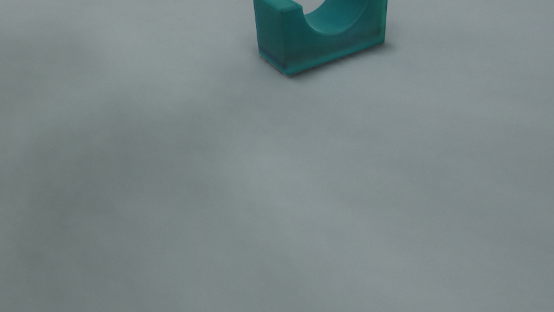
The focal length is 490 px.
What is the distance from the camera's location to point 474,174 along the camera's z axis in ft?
0.556

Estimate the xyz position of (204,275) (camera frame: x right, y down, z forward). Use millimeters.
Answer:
(-22, 35, 143)

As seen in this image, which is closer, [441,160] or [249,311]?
[249,311]

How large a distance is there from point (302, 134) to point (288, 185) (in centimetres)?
3.1

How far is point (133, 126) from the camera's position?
0.209m

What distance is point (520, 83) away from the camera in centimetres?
21.3

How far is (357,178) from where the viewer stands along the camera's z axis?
0.565 ft

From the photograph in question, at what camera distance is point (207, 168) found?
0.183 metres

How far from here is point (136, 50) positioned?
270 millimetres

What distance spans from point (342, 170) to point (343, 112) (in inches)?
1.50

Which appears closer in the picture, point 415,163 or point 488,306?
point 488,306

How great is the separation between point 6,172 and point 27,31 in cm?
15.0

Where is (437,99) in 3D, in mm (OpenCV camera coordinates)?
(68, -24, 208)

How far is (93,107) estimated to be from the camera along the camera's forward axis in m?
0.224

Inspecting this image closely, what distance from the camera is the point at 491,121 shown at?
0.633ft

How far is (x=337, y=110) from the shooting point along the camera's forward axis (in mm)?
207

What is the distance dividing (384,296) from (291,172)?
5.9 cm

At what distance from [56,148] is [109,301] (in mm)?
88

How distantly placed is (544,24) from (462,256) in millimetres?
173

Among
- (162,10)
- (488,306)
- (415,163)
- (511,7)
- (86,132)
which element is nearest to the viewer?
(488,306)

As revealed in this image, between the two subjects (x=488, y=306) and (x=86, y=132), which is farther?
(x=86, y=132)

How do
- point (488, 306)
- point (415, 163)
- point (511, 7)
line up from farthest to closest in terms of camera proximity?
point (511, 7) → point (415, 163) → point (488, 306)

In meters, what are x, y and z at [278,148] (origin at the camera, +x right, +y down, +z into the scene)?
(0.001, -0.003, 0.189)
